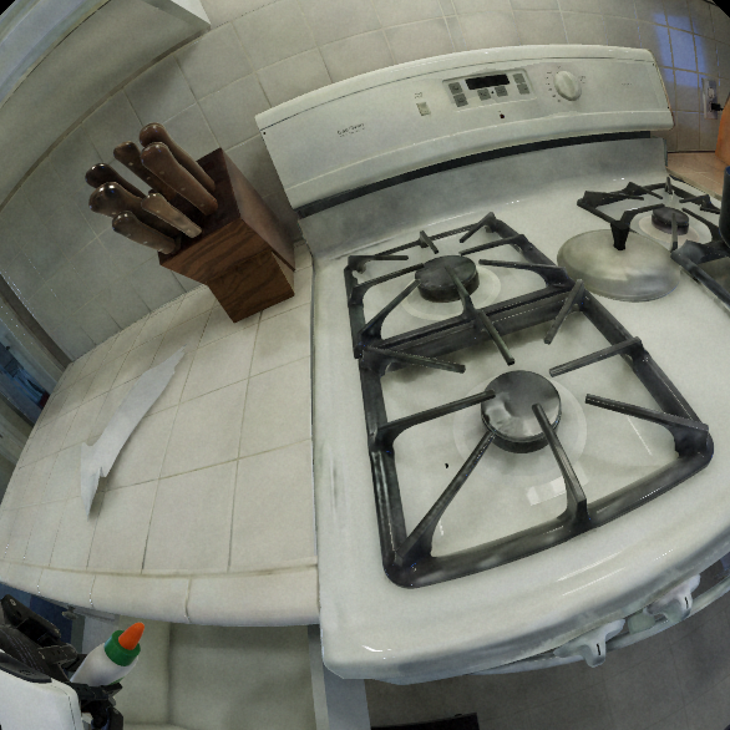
Pixel (94, 491) closer than the white glue bottle at (97, 668)? -> no
What distance separates the burner grate at (401, 558) from the white glue bottle at (97, 668) in cm? Round it. -> Best guess: 25cm.
At what distance from the camera does the burner grate at (401, 558) appear in cm? Round it. -> That's 19cm.
For pixel (89, 282) and pixel (258, 617), how much farther from the camera is the first in cm? Round it. -> Something like 42cm.
What's the difference between how far pixel (530, 236) is and how far pixel (699, 395) is from the camera in cm? Round it. -> by 24cm
Could you estimate how far the metal pot lid at (627, 267) is from the camera in cm? Round it. -> Maybe 30cm.
